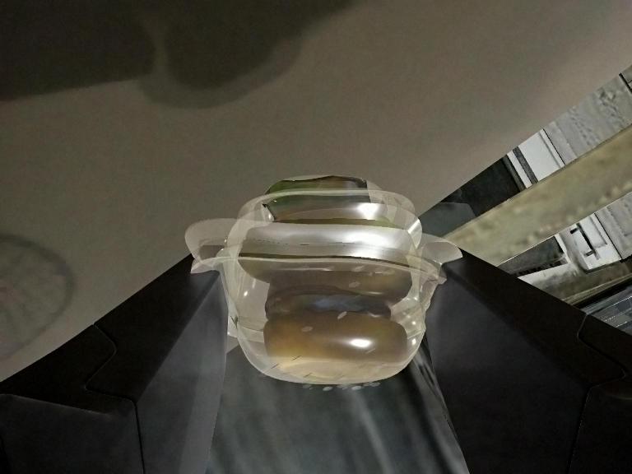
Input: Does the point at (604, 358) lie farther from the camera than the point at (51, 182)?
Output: No
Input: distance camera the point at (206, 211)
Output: ~24.0 cm
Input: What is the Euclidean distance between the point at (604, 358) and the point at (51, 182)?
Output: ~14.9 cm
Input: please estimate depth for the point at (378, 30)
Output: ~17.8 cm
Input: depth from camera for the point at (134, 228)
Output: ~22.7 cm
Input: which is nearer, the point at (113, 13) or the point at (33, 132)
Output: The point at (113, 13)
